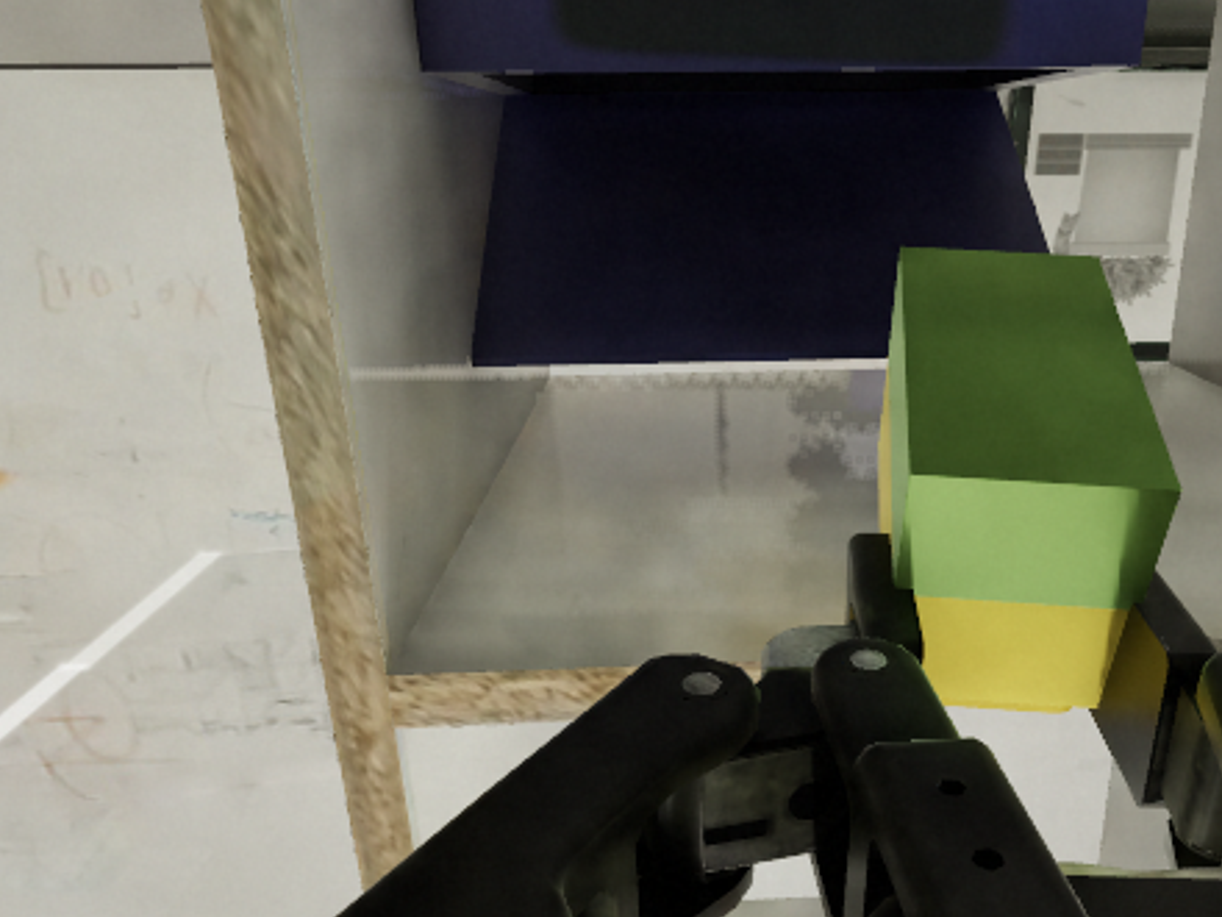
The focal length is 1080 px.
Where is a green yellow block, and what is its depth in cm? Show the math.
Location: (978, 493)
Edges: (891, 422), (1160, 435)
Size in pixels = sqrt((1160 - 891)**2 + (435 - 422)**2) = 269 px
Actual size ~ 3.5 cm
Distance from the camera = focal length * actual size / size in pixels = 1080 * 3.5 / 269 = 14.1 cm
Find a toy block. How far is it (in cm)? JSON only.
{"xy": [1006, 665], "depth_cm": 14.9}
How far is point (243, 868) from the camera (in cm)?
154.2
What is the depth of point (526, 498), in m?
0.325
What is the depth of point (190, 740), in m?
1.460
